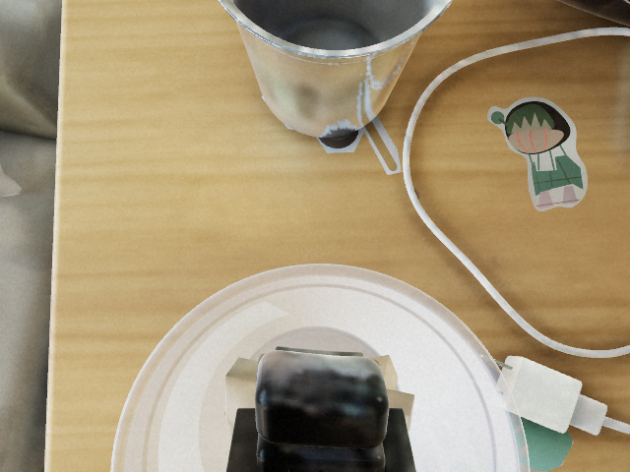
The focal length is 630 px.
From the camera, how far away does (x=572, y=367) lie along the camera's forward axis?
1.026 feet

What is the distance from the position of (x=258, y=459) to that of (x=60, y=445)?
23.6 cm

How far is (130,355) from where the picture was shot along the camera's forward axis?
313mm

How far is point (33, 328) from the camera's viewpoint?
89.9 cm

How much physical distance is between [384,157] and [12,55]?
613 mm

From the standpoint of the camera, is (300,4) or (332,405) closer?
(332,405)

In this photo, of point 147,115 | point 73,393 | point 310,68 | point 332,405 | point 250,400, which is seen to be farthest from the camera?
point 147,115

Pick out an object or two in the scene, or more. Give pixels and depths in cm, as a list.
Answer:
- white charging cable (561, 346): 29.7 cm

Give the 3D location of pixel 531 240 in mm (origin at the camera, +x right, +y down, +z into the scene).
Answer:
(111, 2, 323)

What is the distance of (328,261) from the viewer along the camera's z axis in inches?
12.63

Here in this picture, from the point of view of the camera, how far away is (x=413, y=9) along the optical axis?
279mm

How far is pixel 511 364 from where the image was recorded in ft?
0.986

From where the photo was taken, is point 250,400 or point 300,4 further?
point 300,4

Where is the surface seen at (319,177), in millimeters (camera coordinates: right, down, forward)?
(2, -30, 328)

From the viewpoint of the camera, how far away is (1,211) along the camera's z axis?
2.994ft

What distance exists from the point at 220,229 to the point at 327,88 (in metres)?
0.106

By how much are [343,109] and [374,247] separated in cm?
7.7

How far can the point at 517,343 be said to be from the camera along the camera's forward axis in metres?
0.315
